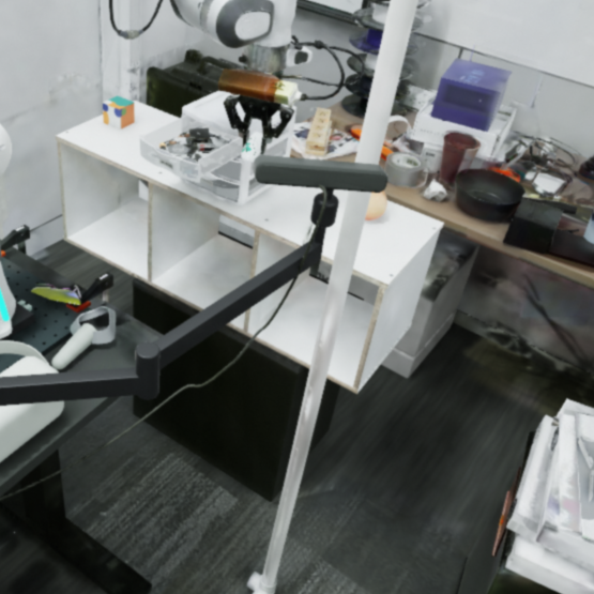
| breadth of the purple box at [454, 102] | 18 cm. |
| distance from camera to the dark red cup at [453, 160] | 179 cm. |
